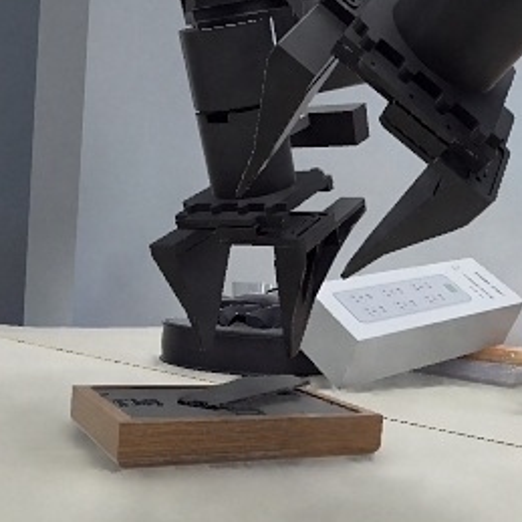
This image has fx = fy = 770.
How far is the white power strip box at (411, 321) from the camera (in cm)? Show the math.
Physical span ≈ 11.2 cm
Opposite edges: (398, 270), (424, 366)
Span in the image = √((424 − 398)² + (366 − 270)²) = 99 px
Depth = focal length × physical span ÷ span in the image = 770 × 11.2 ÷ 99 = 87.1 cm
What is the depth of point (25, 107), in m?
1.755
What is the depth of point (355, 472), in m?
0.455
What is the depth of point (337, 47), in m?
0.313
